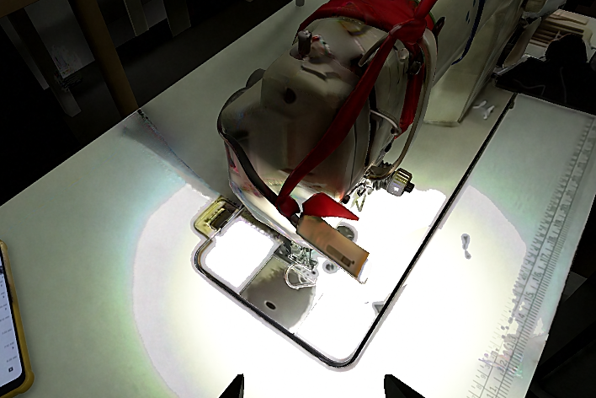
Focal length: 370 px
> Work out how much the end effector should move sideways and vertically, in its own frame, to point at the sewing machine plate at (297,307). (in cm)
In the tool frame, pointing the fingers straight at the sewing machine plate at (297,307) calls for a shift of 1.0 cm to the right and 6.3 cm down.
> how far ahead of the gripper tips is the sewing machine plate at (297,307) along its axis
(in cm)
It's 22.0 cm.
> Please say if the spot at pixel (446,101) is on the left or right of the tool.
Right, that's it.
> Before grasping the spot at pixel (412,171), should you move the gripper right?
yes
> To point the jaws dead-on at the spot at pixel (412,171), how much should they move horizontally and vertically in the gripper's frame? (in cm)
The alignment correction needed for the spot at pixel (412,171) in the gripper's own frame is 15.0 cm to the right and 6.0 cm up.
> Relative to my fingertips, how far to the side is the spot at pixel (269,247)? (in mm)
Roughly 16 mm to the left for the spot at pixel (269,247).
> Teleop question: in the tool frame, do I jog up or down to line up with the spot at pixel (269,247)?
In the end effector's frame, the vertical direction toward the spot at pixel (269,247) is down.
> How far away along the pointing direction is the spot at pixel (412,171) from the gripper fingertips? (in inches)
Roughly 12.9 in.
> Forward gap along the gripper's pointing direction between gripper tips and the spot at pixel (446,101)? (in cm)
Close to 36.2 cm.
